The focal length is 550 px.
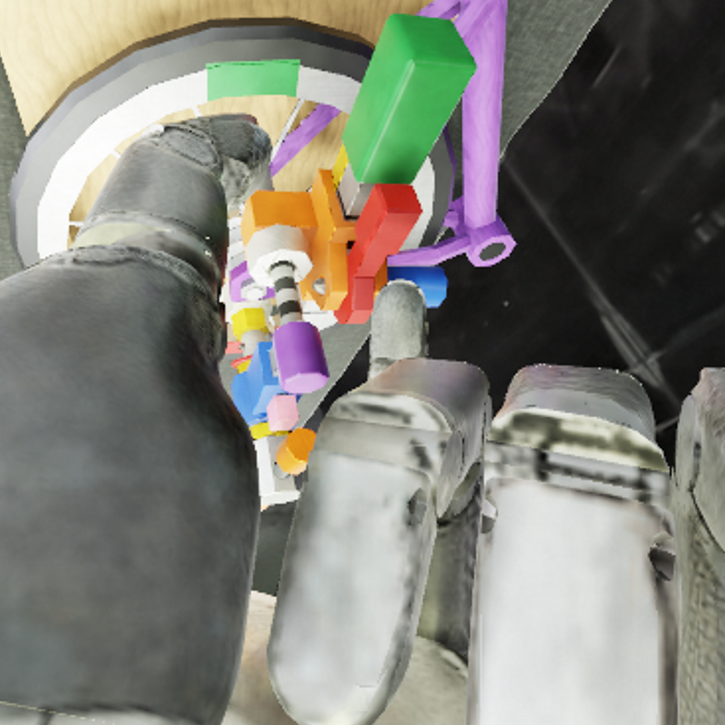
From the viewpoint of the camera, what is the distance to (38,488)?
3.7 centimetres

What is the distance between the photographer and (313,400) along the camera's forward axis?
2.215ft

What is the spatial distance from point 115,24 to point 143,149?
0.23 m

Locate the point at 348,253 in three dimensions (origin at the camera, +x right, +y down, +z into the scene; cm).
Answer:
(-1.0, -4.0, 19.5)

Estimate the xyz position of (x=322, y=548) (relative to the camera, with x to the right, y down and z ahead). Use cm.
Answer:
(-0.6, 1.9, 6.1)

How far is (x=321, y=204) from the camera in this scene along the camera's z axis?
0.20 metres

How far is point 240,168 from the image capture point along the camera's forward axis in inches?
3.83

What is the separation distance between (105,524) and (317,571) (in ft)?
0.09

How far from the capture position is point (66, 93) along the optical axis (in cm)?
22.3

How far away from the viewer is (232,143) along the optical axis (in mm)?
97

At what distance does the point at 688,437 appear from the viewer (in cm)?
7.5

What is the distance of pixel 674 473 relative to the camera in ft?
0.27
